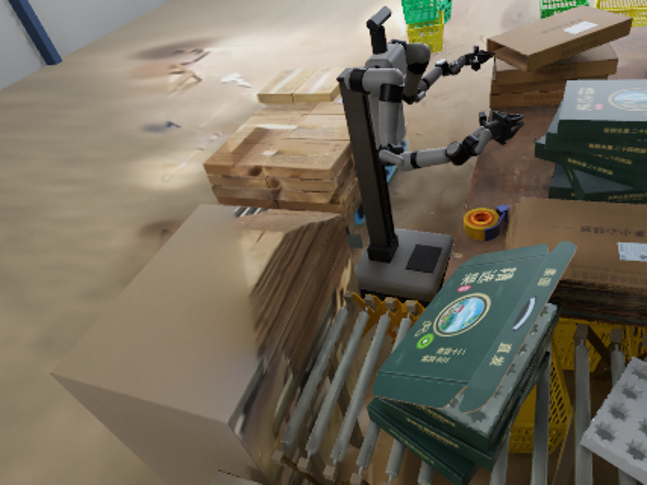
depth reading for the roller conveyor at (x=329, y=475): 1.20 meters
the dark green gift box at (x=487, y=326) camera distance: 1.04 meters
the dark green gift box at (x=487, y=326) / the roller conveyor at (x=329, y=475) distance: 0.57 meters
point (x=291, y=432) or point (x=308, y=243) farther away: Point (x=308, y=243)
estimated depth of the brown shipping carton at (x=597, y=237): 1.39 meters
